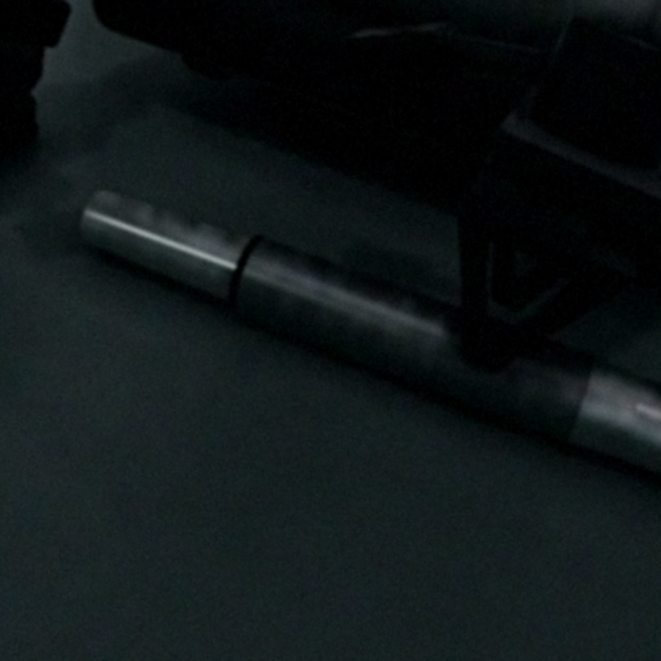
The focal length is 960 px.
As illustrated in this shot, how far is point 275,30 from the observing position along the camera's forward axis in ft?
1.93

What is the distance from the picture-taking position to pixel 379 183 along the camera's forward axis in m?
0.65

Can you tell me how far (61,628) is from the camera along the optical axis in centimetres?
32.5

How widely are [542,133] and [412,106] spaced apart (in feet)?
0.64

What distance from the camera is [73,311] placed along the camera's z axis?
18.16 inches

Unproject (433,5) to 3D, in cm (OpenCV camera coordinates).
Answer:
(6.1, -18.9, 54.9)

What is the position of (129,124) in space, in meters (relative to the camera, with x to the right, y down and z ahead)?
(-0.140, -0.143, 0.648)

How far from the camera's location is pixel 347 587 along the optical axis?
36.8cm

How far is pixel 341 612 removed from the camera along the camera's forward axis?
35.9 cm

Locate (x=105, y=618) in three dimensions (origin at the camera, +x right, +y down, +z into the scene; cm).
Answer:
(-7.6, 9.4, 33.2)

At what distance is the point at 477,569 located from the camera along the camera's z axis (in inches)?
15.34

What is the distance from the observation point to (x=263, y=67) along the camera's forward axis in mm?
603

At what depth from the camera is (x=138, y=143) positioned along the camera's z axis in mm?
626
